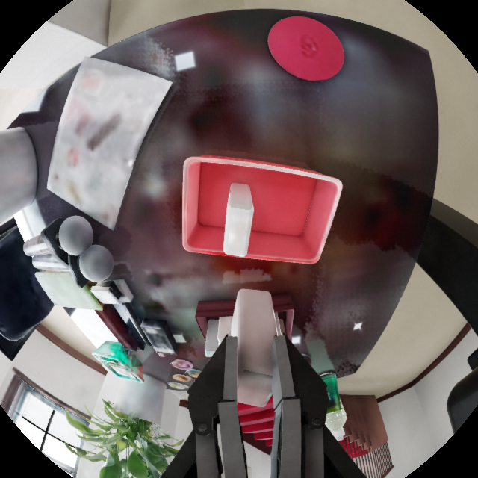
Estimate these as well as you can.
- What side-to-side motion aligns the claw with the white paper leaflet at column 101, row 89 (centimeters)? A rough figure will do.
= left: 18
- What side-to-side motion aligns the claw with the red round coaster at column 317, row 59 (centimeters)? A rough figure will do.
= right: 8
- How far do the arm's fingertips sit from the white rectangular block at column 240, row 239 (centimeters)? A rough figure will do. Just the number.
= 9
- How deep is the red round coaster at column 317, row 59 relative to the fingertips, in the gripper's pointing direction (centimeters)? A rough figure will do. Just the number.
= 16
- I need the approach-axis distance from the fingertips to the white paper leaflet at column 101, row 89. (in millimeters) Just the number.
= 162
